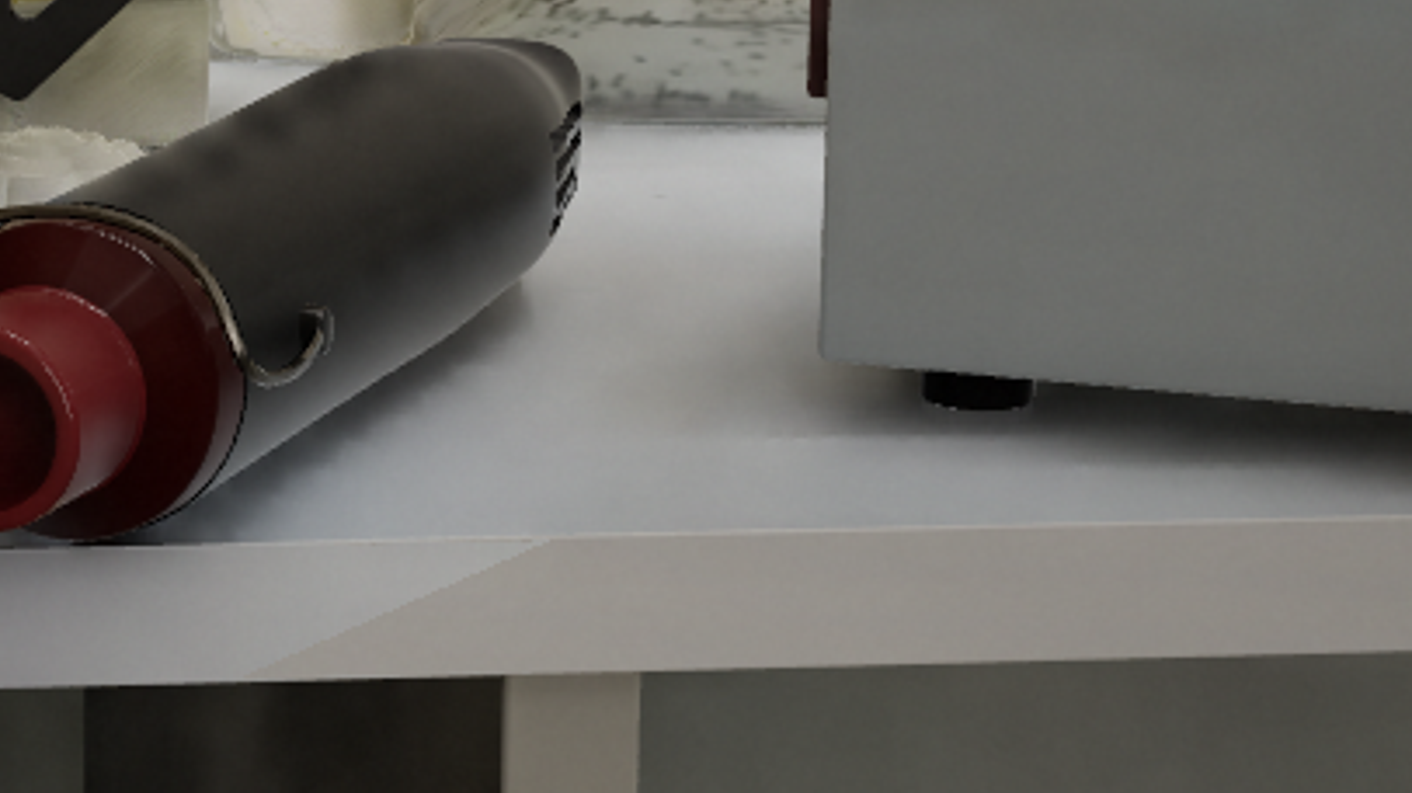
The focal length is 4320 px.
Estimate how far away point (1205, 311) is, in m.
0.581
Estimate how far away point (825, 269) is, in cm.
60.2
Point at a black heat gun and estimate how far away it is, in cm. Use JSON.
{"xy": [297, 304], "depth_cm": 54.4}
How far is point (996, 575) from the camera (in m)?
0.544
